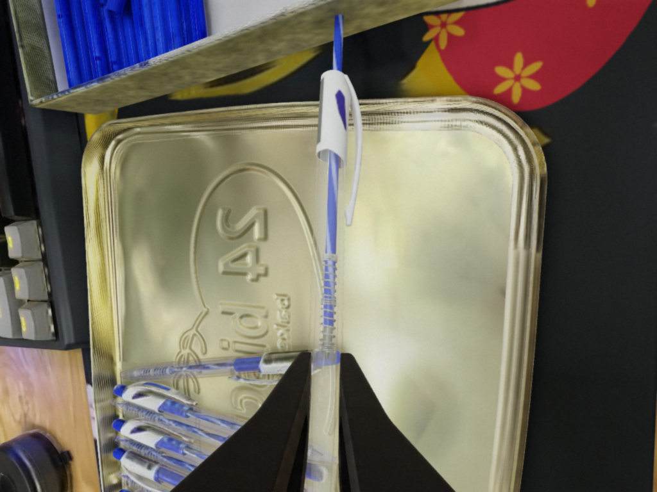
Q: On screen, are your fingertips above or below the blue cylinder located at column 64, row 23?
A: The fingertips appear below the blue cylinder located at column 64, row 23 in the photo.
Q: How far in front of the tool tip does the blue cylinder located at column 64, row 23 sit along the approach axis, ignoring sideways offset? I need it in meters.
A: I'd say 0.138 meters.
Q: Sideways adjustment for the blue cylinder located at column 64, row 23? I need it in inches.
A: From here, 5.3 inches to the left.
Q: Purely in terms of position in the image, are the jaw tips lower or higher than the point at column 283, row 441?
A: In the image, the jaw tips appear higher than the point at column 283, row 441.
